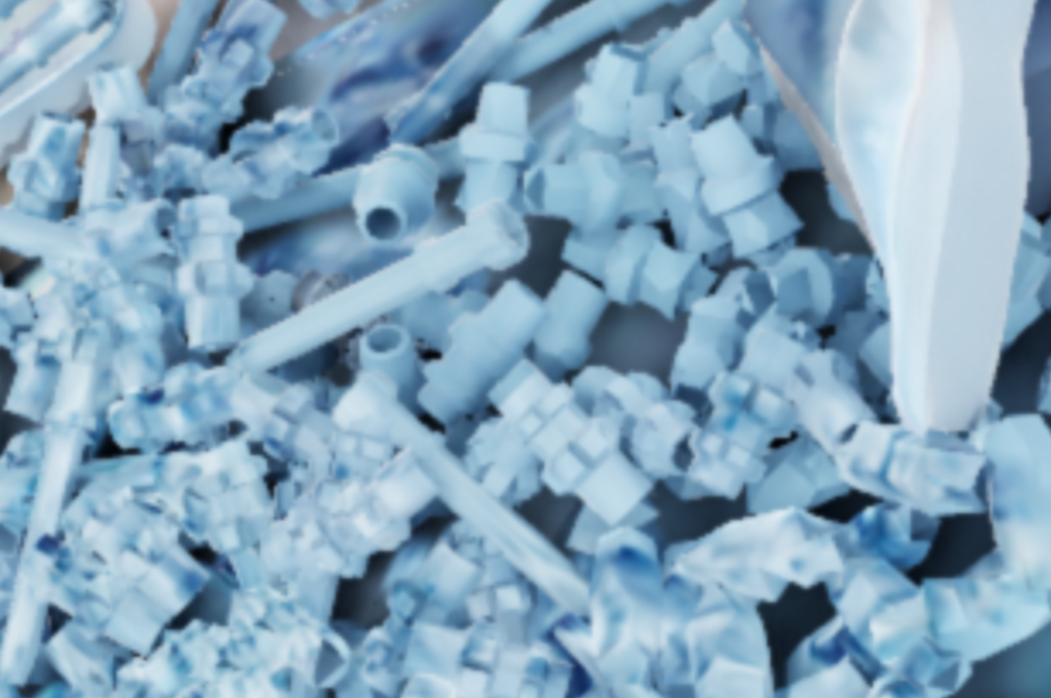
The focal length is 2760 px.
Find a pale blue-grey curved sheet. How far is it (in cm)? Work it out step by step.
Pixel: (960, 76)
Opposite edges: (838, 63), (1019, 75)
Size in the image = √((1019 − 838)² + (75 − 63)²) = 181 px
Real size ≈ 4.5 cm
Distance from the camera = focal length × real size / size in the image = 2760 × 4.5 / 181 = 68.6 cm
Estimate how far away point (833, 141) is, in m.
0.715
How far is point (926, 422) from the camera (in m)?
0.636
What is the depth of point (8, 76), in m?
0.830
